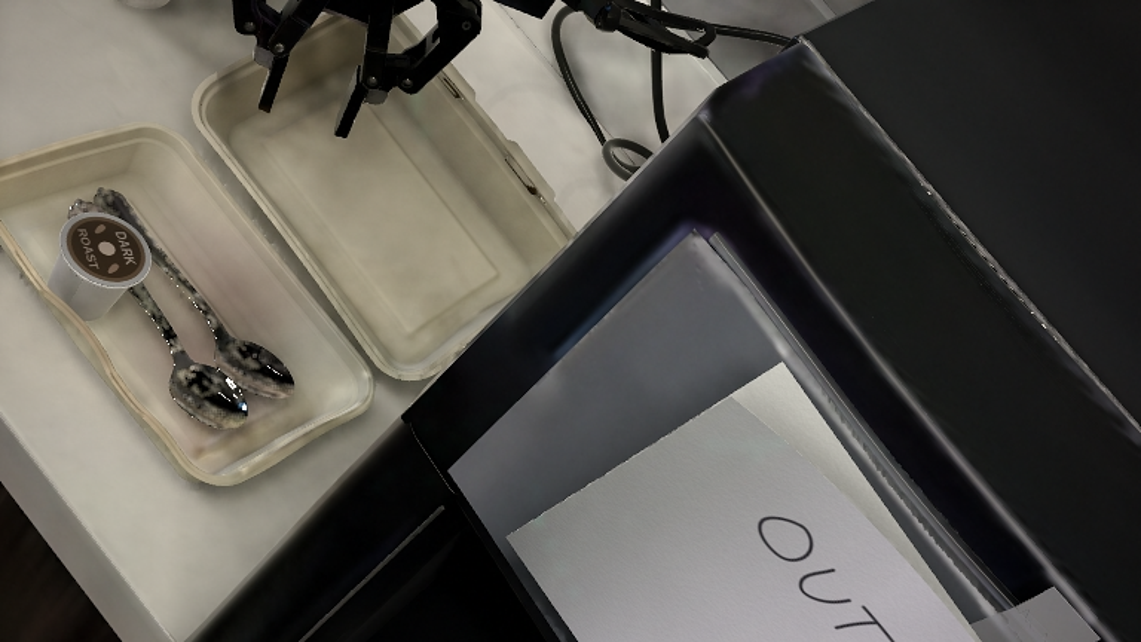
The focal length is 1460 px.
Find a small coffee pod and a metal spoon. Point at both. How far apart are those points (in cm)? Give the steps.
Small coffee pod: at (97, 268), depth ≈ 77.9 cm
Metal spoon: at (254, 375), depth ≈ 85.0 cm
Offset in the image plane ≈ 9.1 cm
Depth offset = 85.0 − 77.9 = 7.1 cm
Straight-line distance = √(offset in the image plane² + depth offset²) = √(9.1² + 7.1²) = 11.5 cm
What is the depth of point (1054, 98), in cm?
59.1
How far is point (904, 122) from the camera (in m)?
0.504
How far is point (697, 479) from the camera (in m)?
0.447
